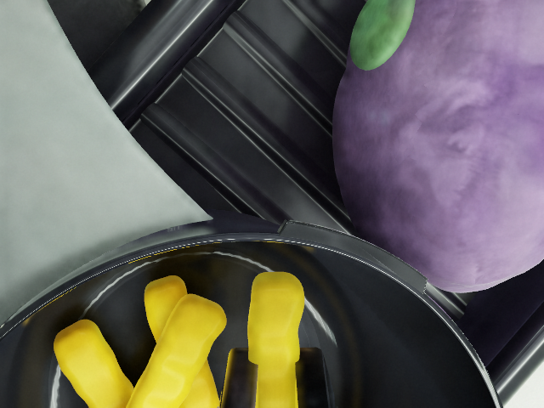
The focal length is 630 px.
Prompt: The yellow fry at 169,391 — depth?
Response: 16.6 centimeters.

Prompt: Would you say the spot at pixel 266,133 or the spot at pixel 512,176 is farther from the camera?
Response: The spot at pixel 266,133.

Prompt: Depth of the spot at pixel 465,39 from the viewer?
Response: 13.5 centimeters.

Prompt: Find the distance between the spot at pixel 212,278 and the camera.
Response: 18.9 centimeters.

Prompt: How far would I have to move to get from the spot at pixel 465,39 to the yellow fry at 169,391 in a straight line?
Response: 11.3 centimeters.

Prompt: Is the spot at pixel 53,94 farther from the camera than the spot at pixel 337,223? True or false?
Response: False.

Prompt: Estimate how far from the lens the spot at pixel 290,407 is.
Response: 14.4 centimeters.

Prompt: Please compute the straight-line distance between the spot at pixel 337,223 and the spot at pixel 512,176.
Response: 7.0 centimeters.

